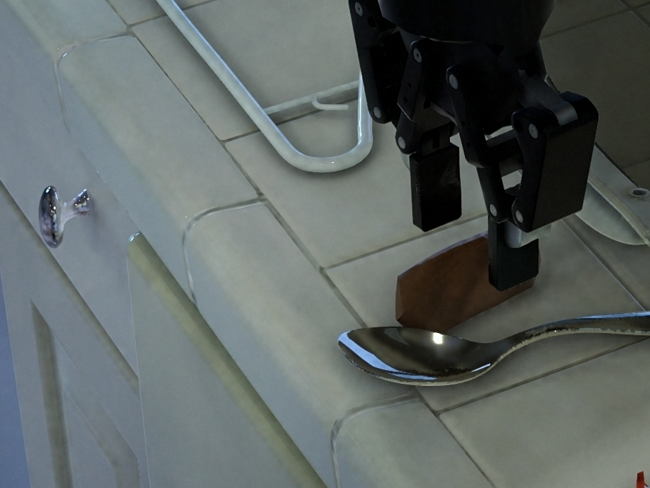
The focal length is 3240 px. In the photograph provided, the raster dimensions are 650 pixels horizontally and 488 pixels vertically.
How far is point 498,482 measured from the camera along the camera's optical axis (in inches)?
52.05

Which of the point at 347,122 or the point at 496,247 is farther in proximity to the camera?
the point at 347,122

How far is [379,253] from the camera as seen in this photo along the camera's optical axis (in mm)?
1446

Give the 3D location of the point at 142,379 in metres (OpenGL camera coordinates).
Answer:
(-0.090, -0.067, -1.599)

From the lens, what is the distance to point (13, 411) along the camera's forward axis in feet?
9.13

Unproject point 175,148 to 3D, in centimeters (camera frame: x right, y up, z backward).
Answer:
(-7.0, 4.4, -151.2)

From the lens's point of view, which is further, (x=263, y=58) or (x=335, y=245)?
(x=263, y=58)

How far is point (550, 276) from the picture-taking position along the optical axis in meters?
1.43

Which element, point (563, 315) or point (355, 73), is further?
point (355, 73)

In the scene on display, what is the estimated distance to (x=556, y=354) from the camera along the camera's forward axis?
4.540 feet

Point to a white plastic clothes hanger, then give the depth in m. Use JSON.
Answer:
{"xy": [217, 64], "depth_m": 1.555}

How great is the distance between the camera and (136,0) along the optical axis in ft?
5.31

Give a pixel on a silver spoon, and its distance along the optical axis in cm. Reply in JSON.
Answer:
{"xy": [422, 352], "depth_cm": 138.0}

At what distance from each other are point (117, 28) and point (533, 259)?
1.074 ft

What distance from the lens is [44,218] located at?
1.65m

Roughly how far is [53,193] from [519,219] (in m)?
0.40

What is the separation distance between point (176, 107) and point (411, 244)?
0.16 meters

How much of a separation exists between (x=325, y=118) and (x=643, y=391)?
0.25 metres

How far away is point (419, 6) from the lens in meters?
1.28
